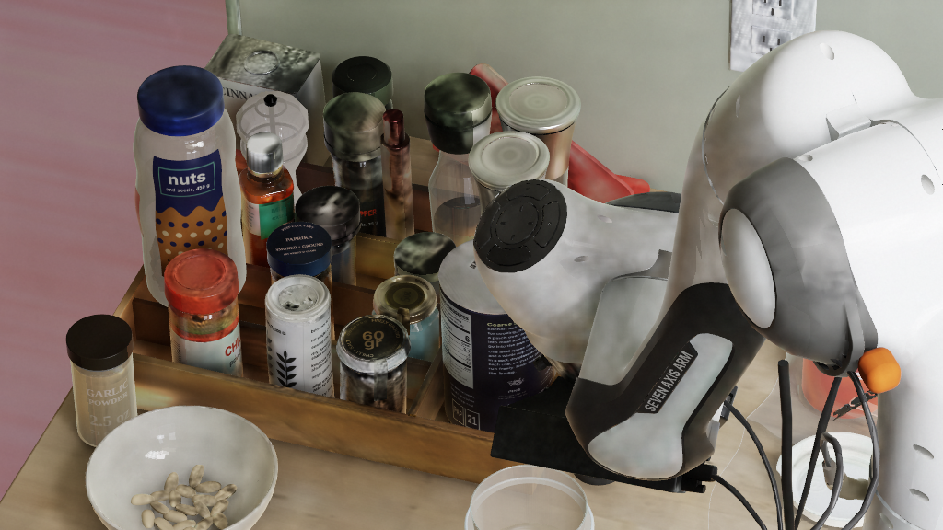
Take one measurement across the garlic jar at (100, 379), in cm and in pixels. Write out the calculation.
True span ≈ 4.7 cm
Opposite edges: (72, 383), (134, 375)
Span in the image = √((134 - 72)² + (383 - 375)²) = 63 px
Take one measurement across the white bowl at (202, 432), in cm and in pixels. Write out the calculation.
True span ≈ 14.3 cm
Opposite edges: (86, 467), (277, 467)
Span in the image = 277 - 86 = 191 px
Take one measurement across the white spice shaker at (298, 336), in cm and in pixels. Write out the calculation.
True span ≈ 4.9 cm
Opposite edges: (266, 338), (330, 335)
Span in the image = √((330 - 266)² + (338 - 335)²) = 64 px
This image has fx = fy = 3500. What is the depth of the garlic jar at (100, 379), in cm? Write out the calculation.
Depth = focal length × true span / span in the image = 3500 × 4.7 / 63 = 261.1 cm
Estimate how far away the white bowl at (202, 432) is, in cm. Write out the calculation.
Depth = focal length × true span / span in the image = 3500 × 14.3 / 191 = 262.0 cm
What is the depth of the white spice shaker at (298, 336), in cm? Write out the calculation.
Depth = focal length × true span / span in the image = 3500 × 4.9 / 64 = 268.0 cm
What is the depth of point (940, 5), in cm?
270.2
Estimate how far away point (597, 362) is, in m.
2.25
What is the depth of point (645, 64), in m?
2.84
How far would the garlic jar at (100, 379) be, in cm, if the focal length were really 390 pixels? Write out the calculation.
Depth = focal length × true span / span in the image = 390 × 4.7 / 63 = 29.1 cm
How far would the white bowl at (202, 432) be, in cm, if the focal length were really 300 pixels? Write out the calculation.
Depth = focal length × true span / span in the image = 300 × 14.3 / 191 = 22.5 cm
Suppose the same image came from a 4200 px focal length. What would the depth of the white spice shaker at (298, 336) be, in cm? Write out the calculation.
Depth = focal length × true span / span in the image = 4200 × 4.9 / 64 = 321.6 cm
